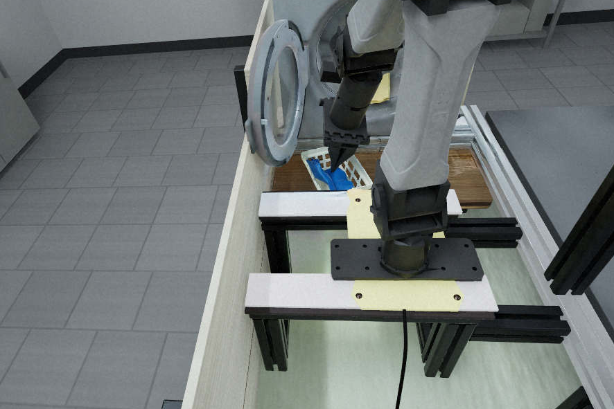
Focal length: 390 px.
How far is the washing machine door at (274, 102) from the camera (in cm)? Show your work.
True size ≈ 23.3 cm
Edges: (266, 164), (287, 20)
Size in pixels = √((287 - 266)² + (164 - 20)²) = 146 px
Distance = focal length · true size / size in pixels = 390 · 23.3 / 146 = 62.2 cm
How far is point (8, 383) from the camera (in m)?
1.51
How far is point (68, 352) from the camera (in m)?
1.58
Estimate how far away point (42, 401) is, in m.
1.45
